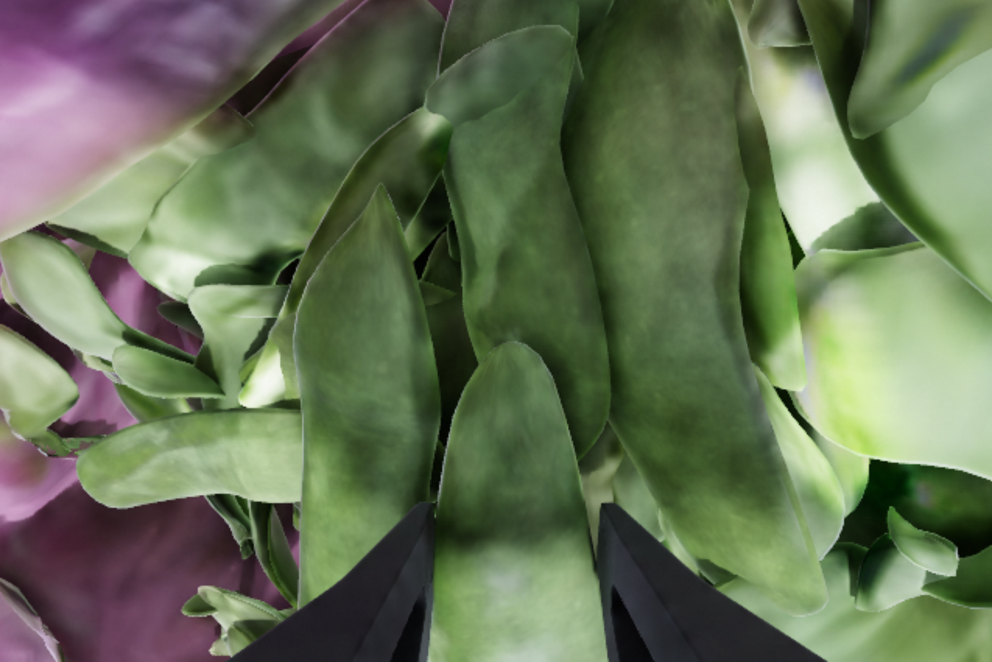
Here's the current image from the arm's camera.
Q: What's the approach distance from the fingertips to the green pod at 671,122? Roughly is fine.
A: Approx. 1 centimetre
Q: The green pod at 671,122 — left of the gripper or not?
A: No
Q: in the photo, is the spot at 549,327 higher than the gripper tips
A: Yes
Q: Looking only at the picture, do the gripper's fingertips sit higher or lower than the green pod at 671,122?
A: Lower
